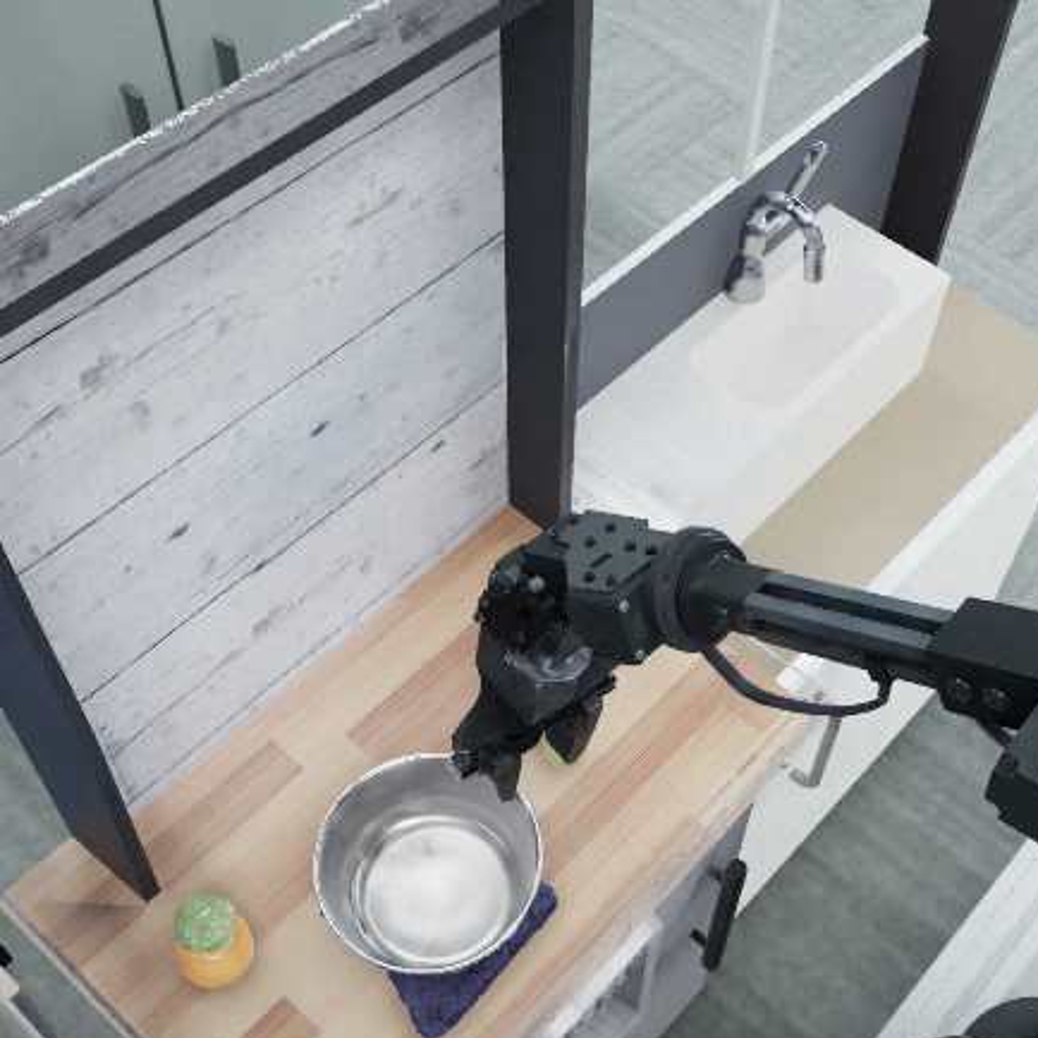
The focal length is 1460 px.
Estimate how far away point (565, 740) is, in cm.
75.2
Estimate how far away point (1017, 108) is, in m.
2.047
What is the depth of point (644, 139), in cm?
197.2
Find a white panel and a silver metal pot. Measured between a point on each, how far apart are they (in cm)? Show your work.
White panel: at (969, 527), depth ≈ 111.2 cm
Silver metal pot: at (446, 905), depth ≈ 78.0 cm
Gap in the image plane ≈ 42.3 cm
Depth gap = 111.2 - 78.0 = 33.2 cm
Total distance = sqrt(gap in the image plane^2 + depth gap^2) = sqrt(42.3^2 + 33.2^2) = 53.8 cm
